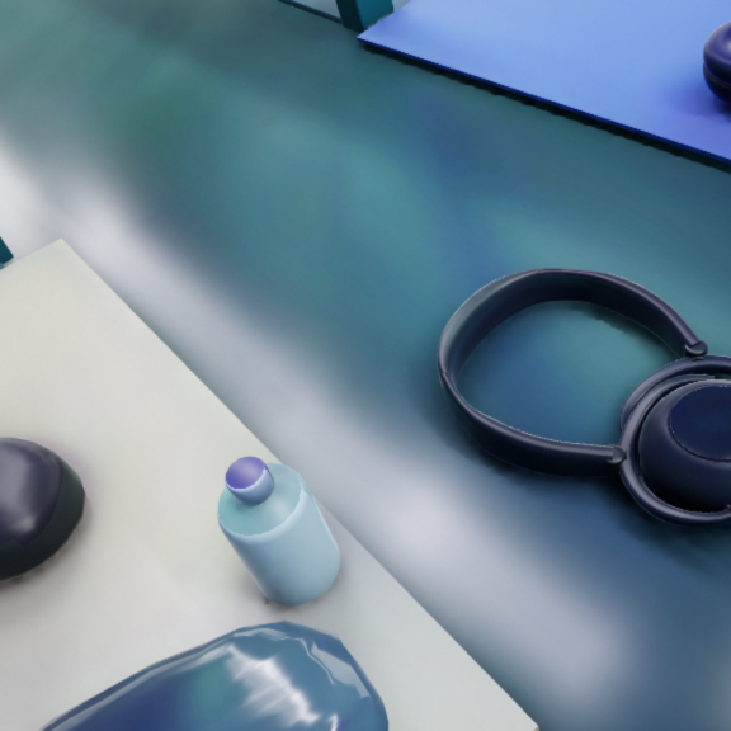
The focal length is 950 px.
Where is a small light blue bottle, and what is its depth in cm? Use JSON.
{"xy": [287, 510], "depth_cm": 46.5}
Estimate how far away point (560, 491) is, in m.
0.533
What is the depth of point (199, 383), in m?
0.645
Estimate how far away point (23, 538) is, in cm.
53.9
